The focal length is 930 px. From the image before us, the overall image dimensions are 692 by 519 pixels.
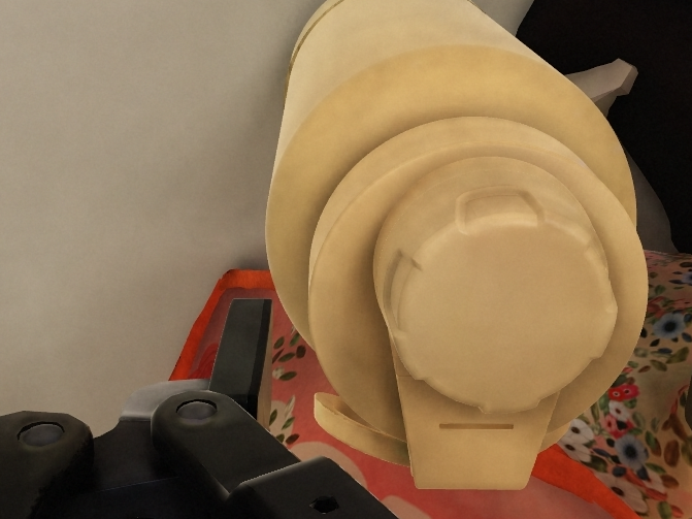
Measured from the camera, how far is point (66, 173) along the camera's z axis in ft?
1.357

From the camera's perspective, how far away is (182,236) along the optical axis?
42.6 centimetres

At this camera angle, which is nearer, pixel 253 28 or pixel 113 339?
pixel 253 28

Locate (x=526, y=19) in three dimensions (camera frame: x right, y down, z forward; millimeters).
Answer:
(76, -100, 391)

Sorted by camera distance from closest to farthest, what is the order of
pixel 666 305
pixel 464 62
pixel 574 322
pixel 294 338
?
1. pixel 574 322
2. pixel 464 62
3. pixel 666 305
4. pixel 294 338

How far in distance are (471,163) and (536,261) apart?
2.5 cm

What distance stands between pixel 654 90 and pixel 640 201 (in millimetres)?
74

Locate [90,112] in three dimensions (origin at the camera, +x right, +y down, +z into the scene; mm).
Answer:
(-110, -63, 404)

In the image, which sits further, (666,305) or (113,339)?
(113,339)

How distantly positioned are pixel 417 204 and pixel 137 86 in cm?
26.3

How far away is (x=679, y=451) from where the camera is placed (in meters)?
0.285

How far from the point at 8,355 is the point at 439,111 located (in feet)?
1.037

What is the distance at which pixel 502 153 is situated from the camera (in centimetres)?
17.4

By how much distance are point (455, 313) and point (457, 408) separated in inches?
1.34

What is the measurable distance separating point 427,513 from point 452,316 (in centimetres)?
15.2

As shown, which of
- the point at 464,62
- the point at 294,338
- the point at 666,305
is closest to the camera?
the point at 464,62

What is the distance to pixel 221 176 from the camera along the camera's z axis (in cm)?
41.6

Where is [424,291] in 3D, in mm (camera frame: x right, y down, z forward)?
(13, 5, 156)

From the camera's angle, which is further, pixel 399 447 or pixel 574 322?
pixel 399 447

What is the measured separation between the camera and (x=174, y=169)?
414mm

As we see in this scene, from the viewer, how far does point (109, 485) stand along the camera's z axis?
0.113 meters

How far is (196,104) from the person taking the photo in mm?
404

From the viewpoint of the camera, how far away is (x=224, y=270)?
43.3cm
